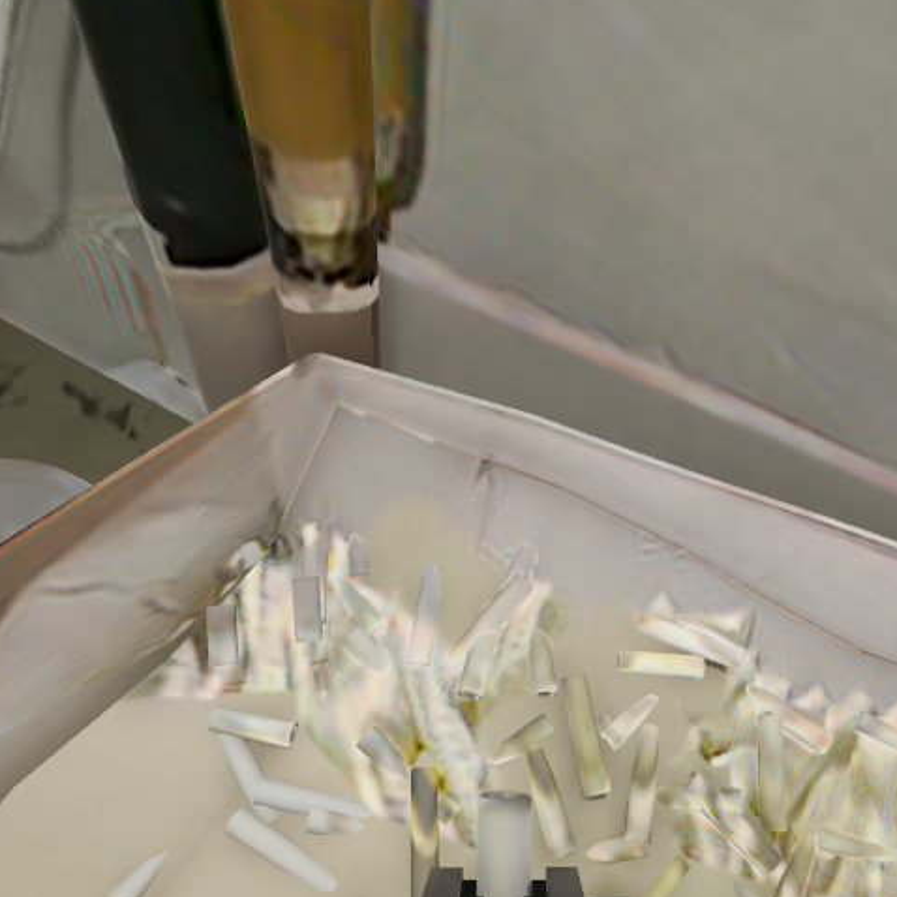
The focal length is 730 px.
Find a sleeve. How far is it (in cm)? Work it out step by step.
Location: (592, 774)
Edges: (573, 675), (597, 793)
Span in pixels = √((597 − 573)² + (793 − 675)²) = 120 px
Physical span ≈ 3.1 cm
Depth = focal length × physical span / span in pixels = 730 × 3.1 / 120 = 18.9 cm
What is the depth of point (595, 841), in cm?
19.6
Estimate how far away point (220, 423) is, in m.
0.189
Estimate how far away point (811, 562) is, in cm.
21.3
